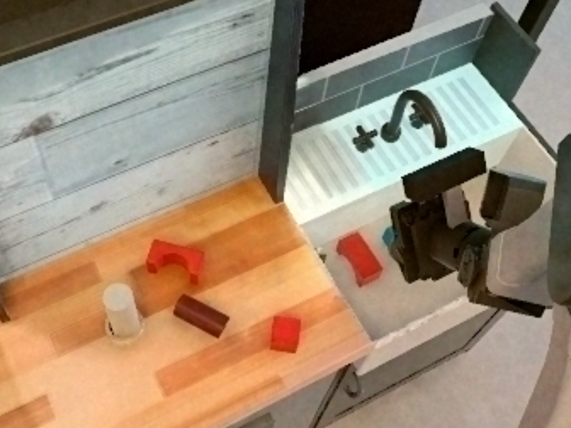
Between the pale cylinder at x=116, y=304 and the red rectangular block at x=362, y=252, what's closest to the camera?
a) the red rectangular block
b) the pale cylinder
b
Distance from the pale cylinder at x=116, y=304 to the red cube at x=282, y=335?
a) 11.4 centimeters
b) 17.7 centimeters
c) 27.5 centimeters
b
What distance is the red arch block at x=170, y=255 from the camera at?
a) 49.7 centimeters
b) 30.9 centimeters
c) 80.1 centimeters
c
